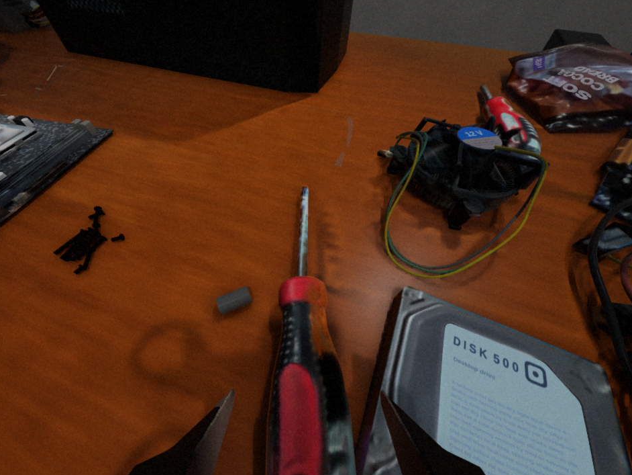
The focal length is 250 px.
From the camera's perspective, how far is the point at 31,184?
0.695ft

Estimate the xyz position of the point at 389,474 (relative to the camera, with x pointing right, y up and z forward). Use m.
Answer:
(0.029, -0.096, 0.107)

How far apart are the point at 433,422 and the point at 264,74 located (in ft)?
1.265

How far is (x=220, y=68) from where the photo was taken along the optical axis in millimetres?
343

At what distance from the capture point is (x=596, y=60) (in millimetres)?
329

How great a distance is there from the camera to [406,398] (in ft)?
0.405

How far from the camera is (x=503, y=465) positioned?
111mm

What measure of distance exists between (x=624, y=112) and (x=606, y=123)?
0.085 ft

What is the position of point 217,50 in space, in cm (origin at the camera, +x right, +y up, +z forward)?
(-13.2, 24.8, 32.6)

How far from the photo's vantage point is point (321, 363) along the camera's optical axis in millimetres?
120

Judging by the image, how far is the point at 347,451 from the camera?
0.342ft

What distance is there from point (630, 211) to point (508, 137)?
111mm

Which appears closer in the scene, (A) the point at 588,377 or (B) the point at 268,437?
(B) the point at 268,437

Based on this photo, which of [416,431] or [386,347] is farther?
[386,347]

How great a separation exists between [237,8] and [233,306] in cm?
33.2

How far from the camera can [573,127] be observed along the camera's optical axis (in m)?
0.295

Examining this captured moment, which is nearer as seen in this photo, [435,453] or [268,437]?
[435,453]

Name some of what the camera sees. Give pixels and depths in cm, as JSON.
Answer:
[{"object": "green wire", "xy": [404, 258], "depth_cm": 18.8}, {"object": "dark grey cable", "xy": [614, 330], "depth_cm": 15.3}, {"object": "snack wrapper", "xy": [566, 90], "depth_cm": 30.0}]
